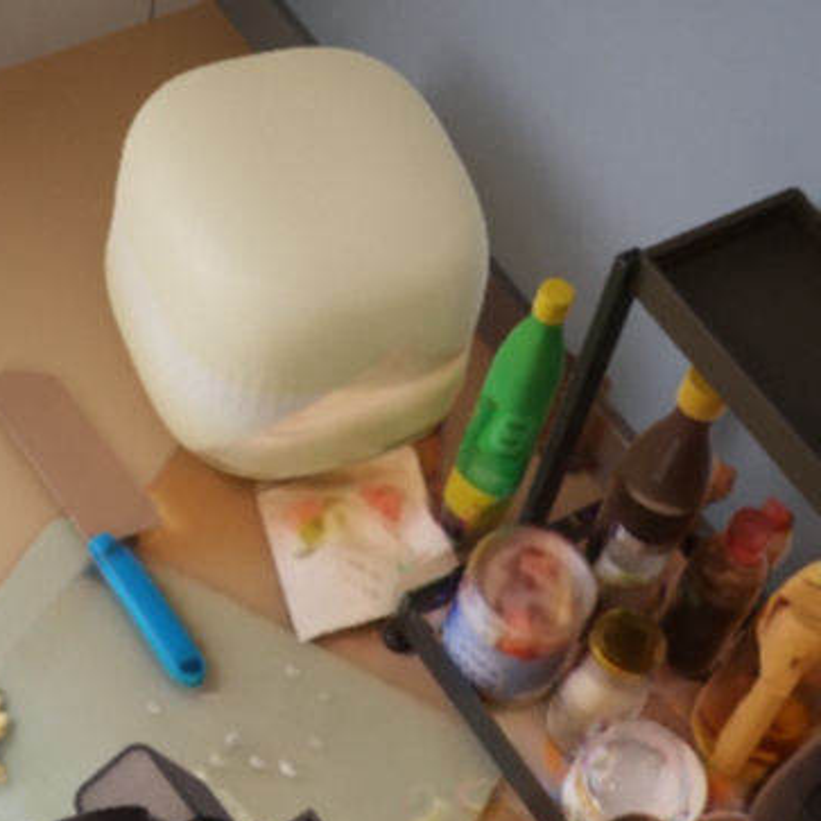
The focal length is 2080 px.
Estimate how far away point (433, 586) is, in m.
1.421
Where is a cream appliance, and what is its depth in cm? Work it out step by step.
Position in the image: (268, 277)
Endpoints: (246, 56), (348, 465)
Apparent span = sqrt((348 - 246)^2 + (465 - 56)^2) = 422 px
Actual span: about 29.5 cm
Distance = focal length * actual span / apparent span = 2080 * 29.5 / 422 = 145.4 cm
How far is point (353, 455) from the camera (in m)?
1.494
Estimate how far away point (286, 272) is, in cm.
136.5
